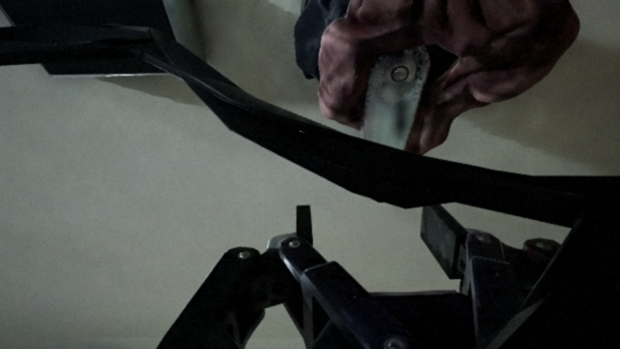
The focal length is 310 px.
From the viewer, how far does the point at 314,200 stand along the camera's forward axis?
31.2 centimetres

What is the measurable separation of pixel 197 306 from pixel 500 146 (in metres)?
0.26

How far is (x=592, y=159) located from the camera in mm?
264

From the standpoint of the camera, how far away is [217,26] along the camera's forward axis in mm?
187

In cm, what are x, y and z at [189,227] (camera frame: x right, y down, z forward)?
(-13.7, 6.0, 35.4)

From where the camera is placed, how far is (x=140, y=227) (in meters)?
0.35

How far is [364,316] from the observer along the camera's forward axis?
0.08 m

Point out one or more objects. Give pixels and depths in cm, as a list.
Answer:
- mauve scrunchie (538,32): 11.0 cm

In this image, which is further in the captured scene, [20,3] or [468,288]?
[20,3]

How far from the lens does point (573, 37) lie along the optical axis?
0.386 feet

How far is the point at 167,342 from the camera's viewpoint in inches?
2.99

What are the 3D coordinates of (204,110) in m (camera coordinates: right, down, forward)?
(-0.078, -0.048, 0.232)

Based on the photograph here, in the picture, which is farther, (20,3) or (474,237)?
(20,3)

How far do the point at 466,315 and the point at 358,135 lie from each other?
6.96 inches

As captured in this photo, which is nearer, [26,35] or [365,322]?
[26,35]

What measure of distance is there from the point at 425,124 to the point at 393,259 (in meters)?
0.28

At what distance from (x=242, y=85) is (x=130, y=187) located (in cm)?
17.1

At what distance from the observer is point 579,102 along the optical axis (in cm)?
22.2
